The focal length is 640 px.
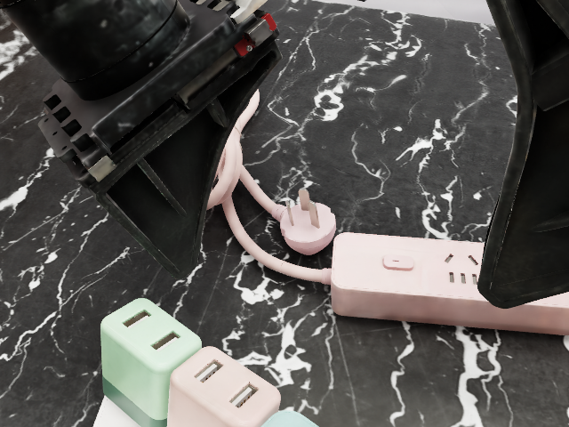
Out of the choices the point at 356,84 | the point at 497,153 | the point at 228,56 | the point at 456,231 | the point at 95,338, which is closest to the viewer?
the point at 228,56

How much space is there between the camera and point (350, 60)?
578 mm

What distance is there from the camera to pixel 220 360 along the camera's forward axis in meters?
0.261

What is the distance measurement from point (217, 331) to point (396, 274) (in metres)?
0.107

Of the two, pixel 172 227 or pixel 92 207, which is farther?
pixel 92 207

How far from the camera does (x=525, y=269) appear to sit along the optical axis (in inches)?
7.74

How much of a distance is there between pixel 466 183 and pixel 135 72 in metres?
0.285

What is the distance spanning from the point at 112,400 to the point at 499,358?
20.6 centimetres

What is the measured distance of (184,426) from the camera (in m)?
0.257

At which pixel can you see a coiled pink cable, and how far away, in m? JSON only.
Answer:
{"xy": [297, 229], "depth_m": 0.396}

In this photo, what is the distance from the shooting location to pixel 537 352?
1.164ft

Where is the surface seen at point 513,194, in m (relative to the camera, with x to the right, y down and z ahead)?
(0.064, -0.005, 0.178)

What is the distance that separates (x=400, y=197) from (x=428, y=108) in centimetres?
11.5

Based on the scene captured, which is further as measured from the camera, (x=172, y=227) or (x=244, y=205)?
(x=244, y=205)

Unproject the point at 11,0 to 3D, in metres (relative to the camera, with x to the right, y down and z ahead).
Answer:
(-0.097, -0.075, 0.226)

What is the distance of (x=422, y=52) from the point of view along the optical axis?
0.589m

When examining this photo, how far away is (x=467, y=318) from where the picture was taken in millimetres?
359

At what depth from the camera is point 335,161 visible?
0.476 meters
